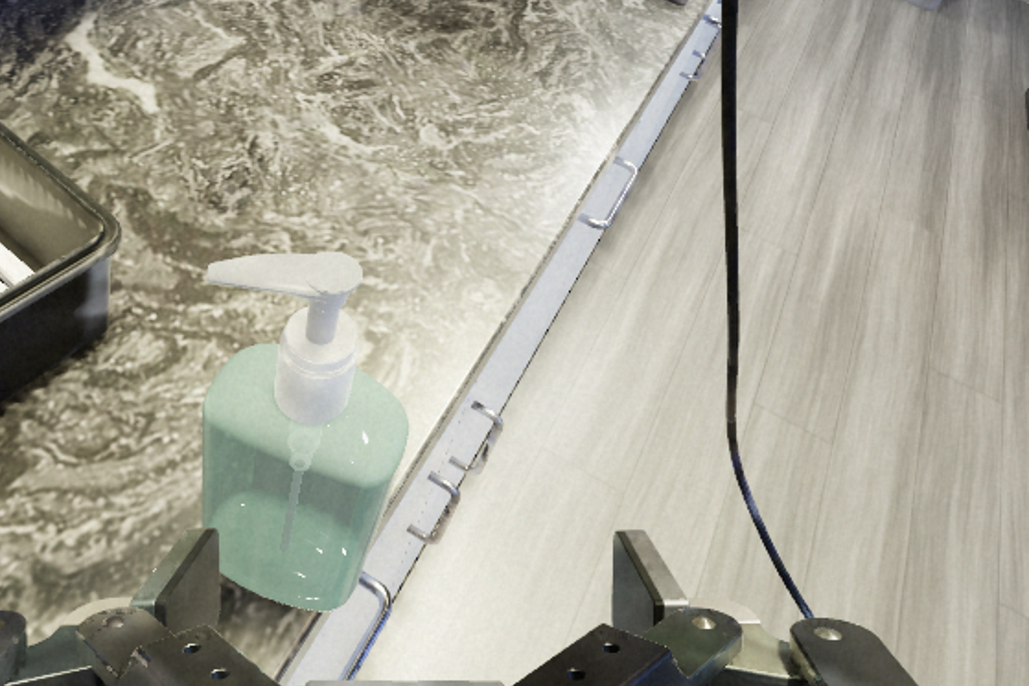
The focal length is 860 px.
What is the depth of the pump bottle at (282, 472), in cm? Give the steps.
Actual size ≈ 7.1 cm
Edges: (202, 446), (386, 507)
Size in the image = sqrt((386 - 202)^2 + (507 - 446)^2) = 194 px
Distance from the camera = focal length * actual size / size in the image = 860 * 7.1 / 194 = 31.5 cm
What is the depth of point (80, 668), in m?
0.136
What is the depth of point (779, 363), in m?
1.661
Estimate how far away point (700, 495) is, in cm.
142.4
